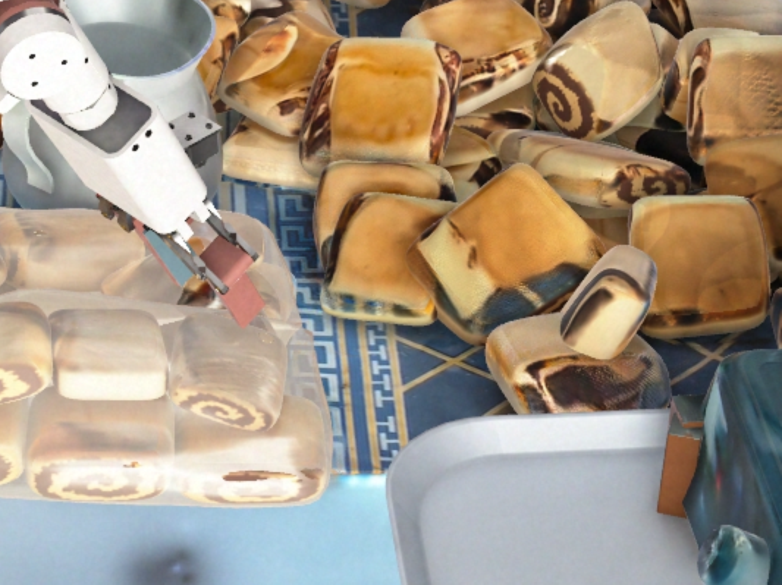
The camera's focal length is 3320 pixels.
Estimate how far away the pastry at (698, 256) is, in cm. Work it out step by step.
Real size ≈ 10.9 cm
Edges: (693, 196), (706, 335)
Size in pixels = √((706 − 693)² + (335 − 196)²) = 140 px
Depth = focal length × real size / size in pixels = 3320 × 10.9 / 140 = 258.5 cm
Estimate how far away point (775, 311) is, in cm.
244.6
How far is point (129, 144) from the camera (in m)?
1.86
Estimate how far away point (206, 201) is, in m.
1.93
